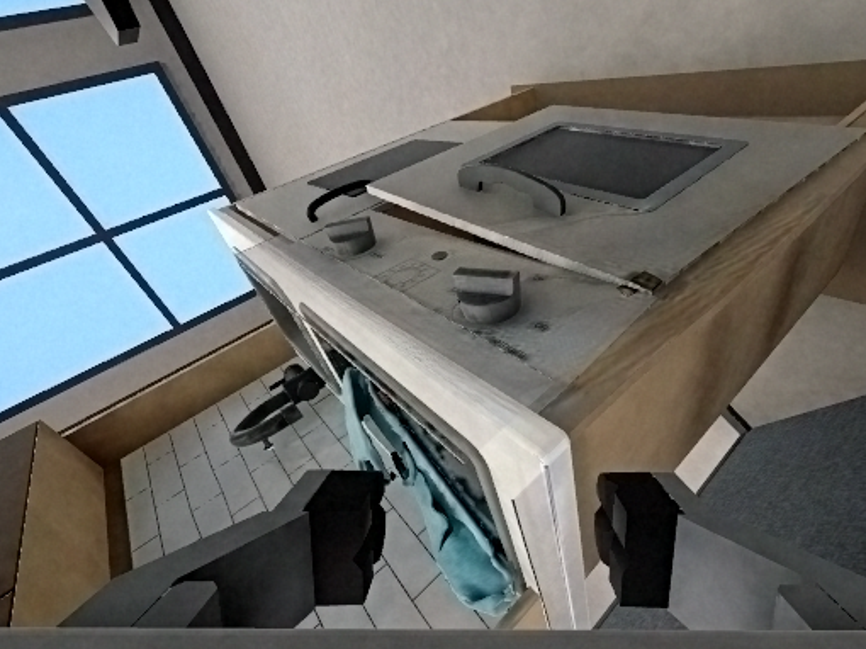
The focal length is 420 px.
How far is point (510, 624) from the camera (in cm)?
29.8
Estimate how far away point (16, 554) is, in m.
0.385
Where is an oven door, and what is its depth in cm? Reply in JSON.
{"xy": [647, 184], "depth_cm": 34.8}
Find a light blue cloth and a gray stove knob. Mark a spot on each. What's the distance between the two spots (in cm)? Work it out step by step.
Light blue cloth: at (467, 547), depth ≈ 32.4 cm
Gray stove knob: at (483, 303), depth ≈ 24.0 cm
Gap in the image plane ≈ 18.2 cm
Depth gap = 32.4 - 24.0 = 8.4 cm
Distance = sqrt(gap in the image plane^2 + depth gap^2) = sqrt(18.2^2 + 8.4^2) = 20.0 cm
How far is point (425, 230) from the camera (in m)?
0.384
